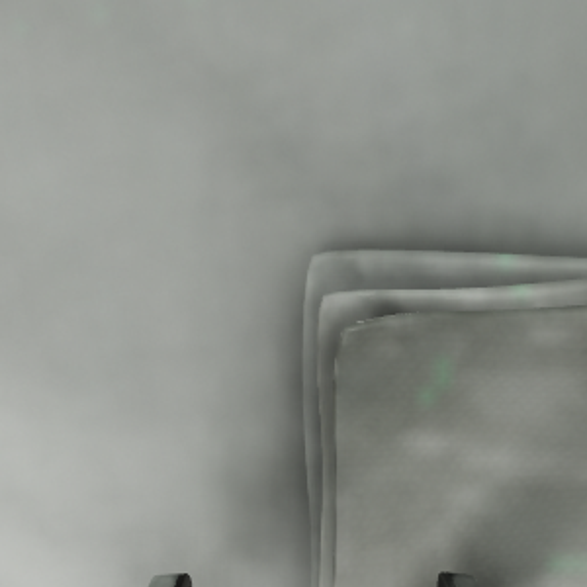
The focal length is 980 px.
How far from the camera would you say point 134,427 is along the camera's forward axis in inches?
7.62

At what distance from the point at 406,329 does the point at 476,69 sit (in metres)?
0.048

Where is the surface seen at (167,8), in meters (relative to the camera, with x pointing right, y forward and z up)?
(-0.022, 0.172, 0.050)

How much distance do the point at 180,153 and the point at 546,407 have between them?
8.1 cm

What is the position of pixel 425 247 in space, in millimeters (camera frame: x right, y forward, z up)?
(24, 180, 9)

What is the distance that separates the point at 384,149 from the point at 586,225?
39mm

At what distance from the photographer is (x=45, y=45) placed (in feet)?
0.576

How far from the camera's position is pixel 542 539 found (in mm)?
185

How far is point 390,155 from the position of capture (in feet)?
0.578

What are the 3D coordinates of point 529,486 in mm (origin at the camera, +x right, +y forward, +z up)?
(44, 182, -36)

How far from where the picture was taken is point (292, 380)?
189mm

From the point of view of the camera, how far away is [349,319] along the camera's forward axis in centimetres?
17.4

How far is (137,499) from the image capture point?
19.8 centimetres

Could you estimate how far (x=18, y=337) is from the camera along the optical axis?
0.625ft

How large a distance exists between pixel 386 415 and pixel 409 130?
2.01 inches

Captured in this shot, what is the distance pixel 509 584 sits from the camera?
0.187 metres
